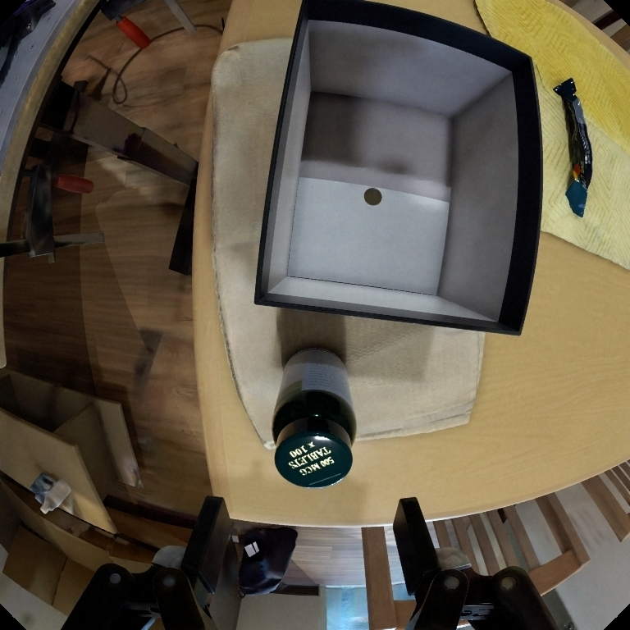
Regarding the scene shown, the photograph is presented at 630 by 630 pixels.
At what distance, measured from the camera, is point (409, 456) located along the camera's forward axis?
263mm

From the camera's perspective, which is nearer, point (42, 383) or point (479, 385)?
point (479, 385)

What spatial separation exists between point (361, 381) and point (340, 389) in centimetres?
6.9

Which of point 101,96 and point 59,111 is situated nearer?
point 59,111

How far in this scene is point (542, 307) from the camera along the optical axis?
0.227 m

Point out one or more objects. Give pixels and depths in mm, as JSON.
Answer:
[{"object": "black box", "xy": [412, 161], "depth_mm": 191}, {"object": "chair", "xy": [592, 487], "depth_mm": 407}, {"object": "rucksack", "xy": [271, 548], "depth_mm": 1160}, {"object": "snack bar", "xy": [581, 137], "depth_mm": 162}]

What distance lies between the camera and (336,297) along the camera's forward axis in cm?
14.2

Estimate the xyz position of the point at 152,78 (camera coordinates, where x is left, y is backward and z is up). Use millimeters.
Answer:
(667, -802, 974)

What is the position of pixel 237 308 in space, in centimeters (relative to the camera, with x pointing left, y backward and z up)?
(6.0, -22.3, 0.5)

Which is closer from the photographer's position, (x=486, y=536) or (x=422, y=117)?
(x=422, y=117)

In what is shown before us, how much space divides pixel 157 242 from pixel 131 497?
4.878 feet

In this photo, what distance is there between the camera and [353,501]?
278mm

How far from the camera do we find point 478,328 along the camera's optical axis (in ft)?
0.368

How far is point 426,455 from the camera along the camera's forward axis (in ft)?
0.863

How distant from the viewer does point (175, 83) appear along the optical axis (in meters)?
0.815

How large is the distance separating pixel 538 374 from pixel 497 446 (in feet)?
0.304

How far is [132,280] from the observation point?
0.996m

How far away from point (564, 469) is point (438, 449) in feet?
0.861
